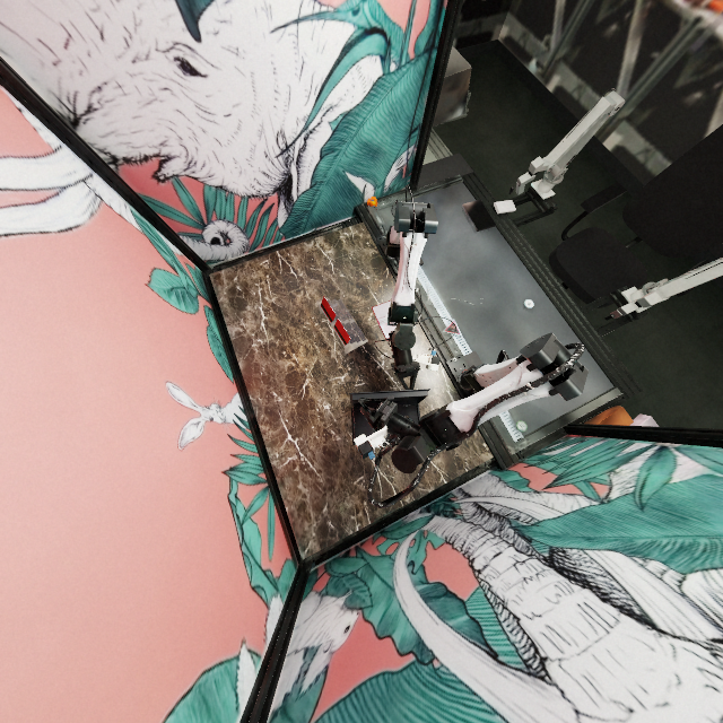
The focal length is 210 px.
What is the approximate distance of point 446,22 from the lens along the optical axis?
1.918 feet

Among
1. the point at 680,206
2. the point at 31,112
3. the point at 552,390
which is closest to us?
the point at 552,390

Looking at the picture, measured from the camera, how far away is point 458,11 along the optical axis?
0.563 meters

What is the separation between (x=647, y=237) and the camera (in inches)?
47.71

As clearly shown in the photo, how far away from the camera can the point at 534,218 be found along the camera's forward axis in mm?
1029

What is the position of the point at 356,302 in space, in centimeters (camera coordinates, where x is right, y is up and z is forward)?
(-2.1, 24.3, 86.8)

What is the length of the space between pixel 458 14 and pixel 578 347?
0.936 metres

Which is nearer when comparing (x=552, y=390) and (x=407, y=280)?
(x=552, y=390)

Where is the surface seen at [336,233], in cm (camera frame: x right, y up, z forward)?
(-11.4, 57.5, 94.9)

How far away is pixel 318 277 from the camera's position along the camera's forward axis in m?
0.892

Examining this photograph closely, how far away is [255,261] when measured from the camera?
903 millimetres

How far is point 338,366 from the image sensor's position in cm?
79.9

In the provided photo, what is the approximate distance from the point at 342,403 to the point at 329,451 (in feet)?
0.543

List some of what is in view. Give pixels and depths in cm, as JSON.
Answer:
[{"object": "clear plastic rack", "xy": [358, 339], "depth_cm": 80.1}]

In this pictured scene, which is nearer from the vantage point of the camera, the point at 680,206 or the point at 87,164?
the point at 87,164

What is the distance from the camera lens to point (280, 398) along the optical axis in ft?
2.507

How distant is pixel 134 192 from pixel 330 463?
1020mm

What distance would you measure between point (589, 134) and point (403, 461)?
132.7 cm
